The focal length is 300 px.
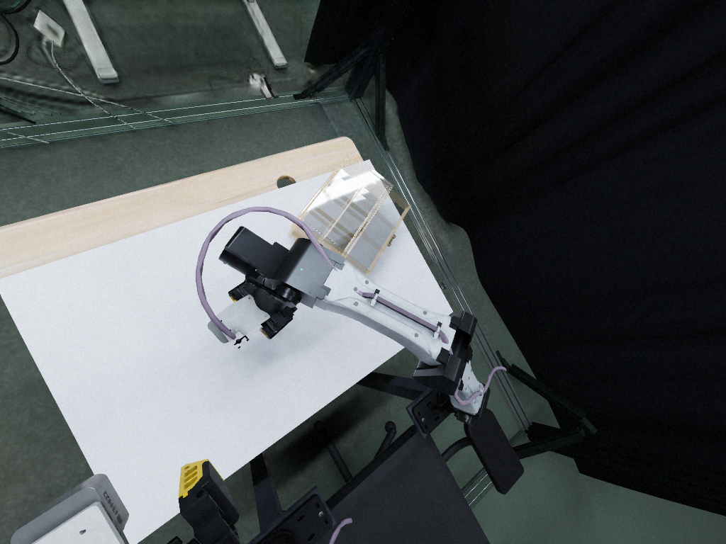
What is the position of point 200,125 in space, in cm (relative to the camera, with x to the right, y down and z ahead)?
(-71.4, -64.5, 133.2)

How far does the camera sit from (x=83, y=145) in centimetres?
115.0

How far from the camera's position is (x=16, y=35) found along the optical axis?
1.11 m

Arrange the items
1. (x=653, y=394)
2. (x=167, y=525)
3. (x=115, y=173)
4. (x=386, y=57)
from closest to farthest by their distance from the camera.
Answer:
(x=167, y=525), (x=115, y=173), (x=653, y=394), (x=386, y=57)

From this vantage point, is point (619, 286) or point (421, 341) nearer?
point (421, 341)

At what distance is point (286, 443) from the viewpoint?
117.3cm

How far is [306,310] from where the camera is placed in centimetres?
69.0

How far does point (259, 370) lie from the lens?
62.4cm

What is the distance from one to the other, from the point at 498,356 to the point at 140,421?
158.7 centimetres

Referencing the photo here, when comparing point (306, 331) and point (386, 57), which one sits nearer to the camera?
point (306, 331)

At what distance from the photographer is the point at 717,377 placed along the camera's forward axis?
108.7 cm

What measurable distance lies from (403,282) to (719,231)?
1029mm

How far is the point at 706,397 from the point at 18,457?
233.2cm

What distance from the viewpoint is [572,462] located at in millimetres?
1663

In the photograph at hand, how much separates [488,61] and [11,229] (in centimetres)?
148.8

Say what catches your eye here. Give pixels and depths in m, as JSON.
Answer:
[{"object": "clear compartment box", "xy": [358, 219], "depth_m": 0.678}]

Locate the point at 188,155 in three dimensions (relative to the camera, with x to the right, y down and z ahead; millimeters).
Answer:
(-742, -495, 1284)

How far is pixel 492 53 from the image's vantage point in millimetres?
1158
